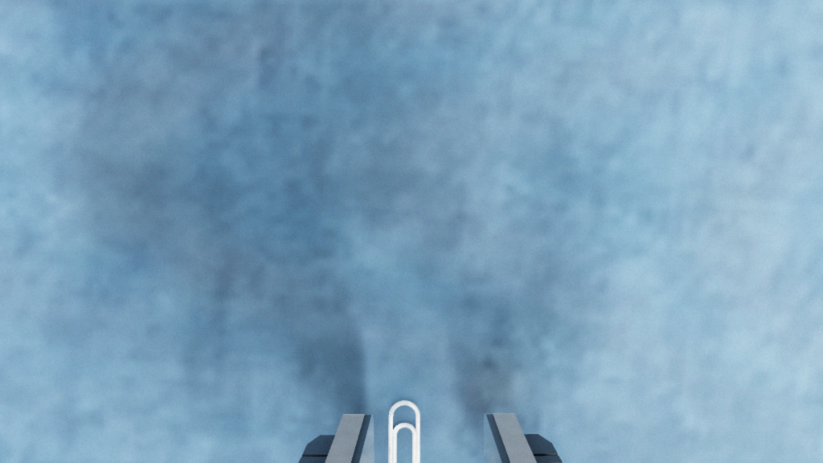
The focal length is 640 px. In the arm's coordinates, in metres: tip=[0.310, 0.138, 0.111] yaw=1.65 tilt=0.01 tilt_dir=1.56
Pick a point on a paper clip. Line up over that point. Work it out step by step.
Paper clip: at (415, 452)
Going straight down, the gripper lands at: (426, 426)
Offset right in the picture ≈ -0.004 m
Offset up in the picture ≈ -0.007 m
Picture right, in the arm's axes = (cos(yaw), sin(yaw)) = (cos(1.65), sin(1.65)) = (-0.079, 0.997)
Picture up, in the arm's axes = (-sin(yaw), cos(yaw)) = (-0.997, -0.079)
Move = offset right × picture right + offset up × picture up = -0.004 × (-0.079, 0.997) + (-0.007) × (-0.997, -0.079) = (0.007, -0.003) m
Goal = tip + move = (0.310, 0.138) + (0.007, -0.003) = (0.317, 0.135) m
Length of the move = √(0.007² + (-0.003)²) = 0.008 m
Lined up already (within 0.02 m)? 0.008 < 0.02, so yes
